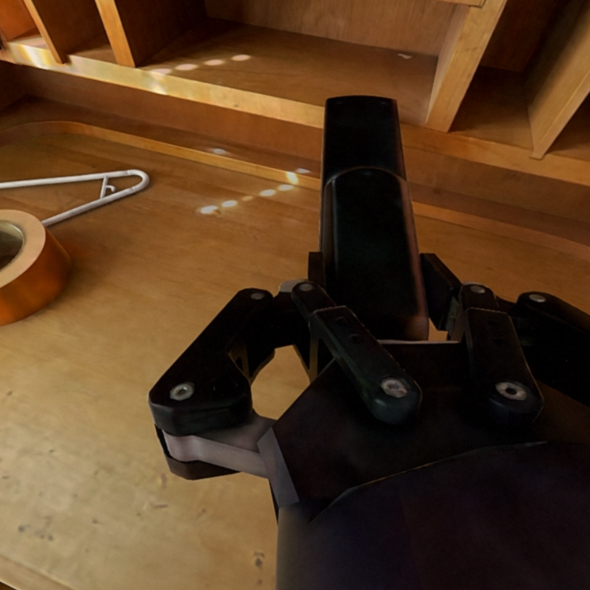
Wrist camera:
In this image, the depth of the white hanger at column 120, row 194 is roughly 42.5cm.
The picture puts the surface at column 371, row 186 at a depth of 17.8cm.
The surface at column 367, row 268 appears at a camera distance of 14.9cm.
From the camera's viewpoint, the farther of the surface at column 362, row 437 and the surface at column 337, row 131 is the surface at column 337, row 131.
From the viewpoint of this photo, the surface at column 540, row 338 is 12.1cm away.
